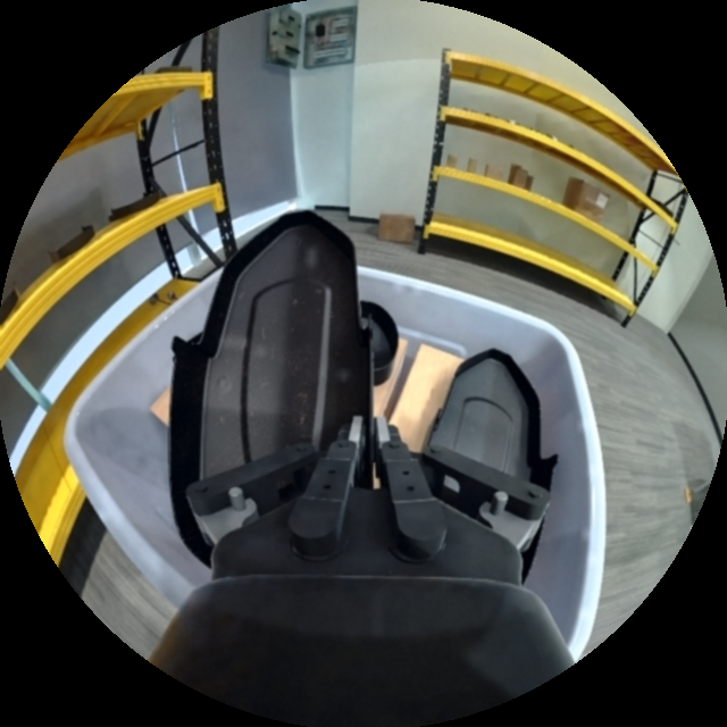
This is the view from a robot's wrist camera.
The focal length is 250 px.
So how far away from us is the spot at (152, 557) in this picture?
A. 16.0 cm
B. 9.7 cm
B
How far does the camera sit from the small carton at (401, 225)?
A. 343.6 cm
B. 166.9 cm
B
What's the range from the camera to the spot at (456, 230)?
A. 147.0 cm
B. 67.6 cm
A
For the spot at (287, 500) and the spot at (115, 411), whose distance to the camera is larger?
A. the spot at (287, 500)
B. the spot at (115, 411)
B
